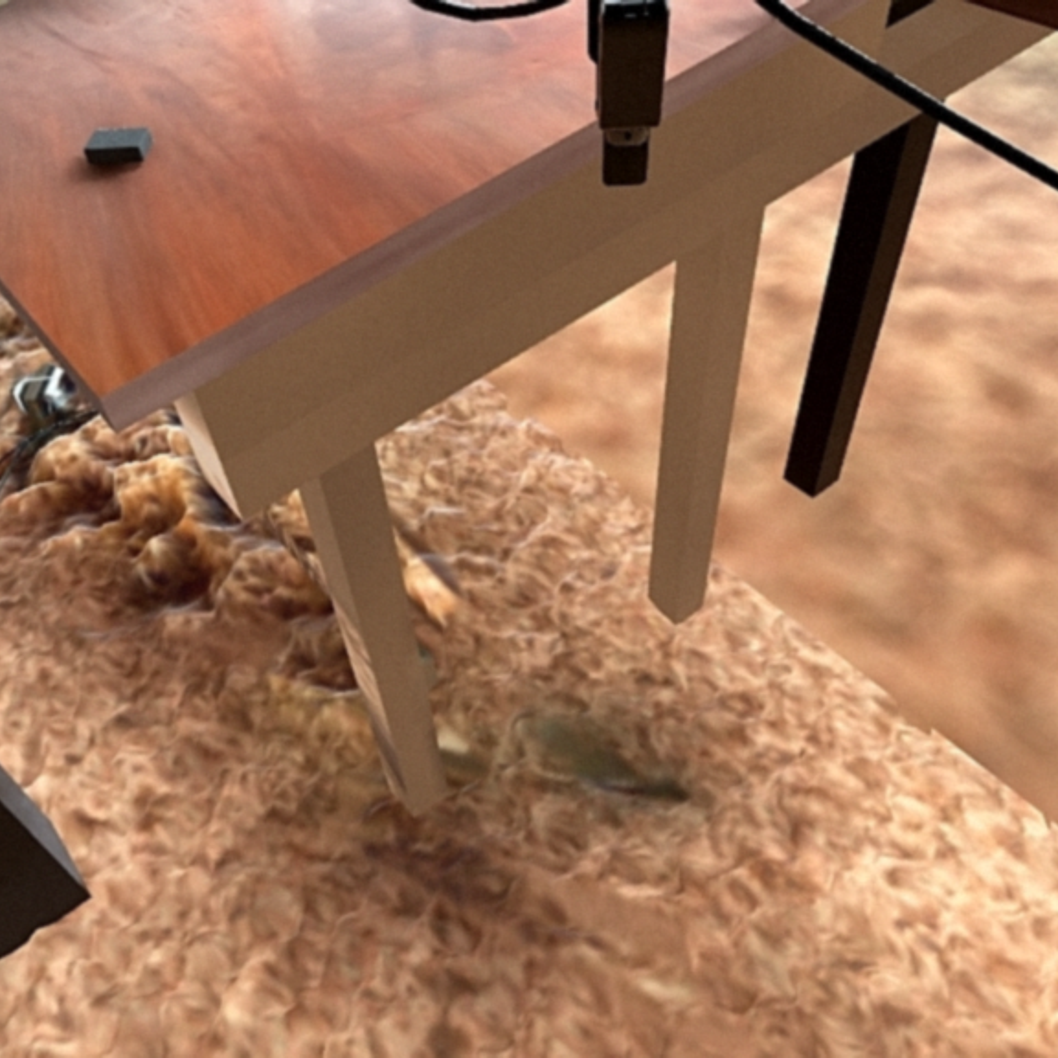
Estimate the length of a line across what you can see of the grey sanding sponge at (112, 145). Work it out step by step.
True size ≈ 4.5 cm
Opposite edges: (86, 145), (152, 145)
Size in pixels = 152 − 86 = 66 px
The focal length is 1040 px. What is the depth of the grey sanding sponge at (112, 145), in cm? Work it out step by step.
Distance = focal length × true size / size in pixels = 1040 × 4.5 / 66 = 70.9 cm
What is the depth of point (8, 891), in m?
1.255
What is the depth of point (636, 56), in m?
0.434
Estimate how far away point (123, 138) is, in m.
0.730
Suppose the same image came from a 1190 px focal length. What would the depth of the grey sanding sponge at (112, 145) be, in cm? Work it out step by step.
Distance = focal length × true size / size in pixels = 1190 × 4.5 / 66 = 81.1 cm
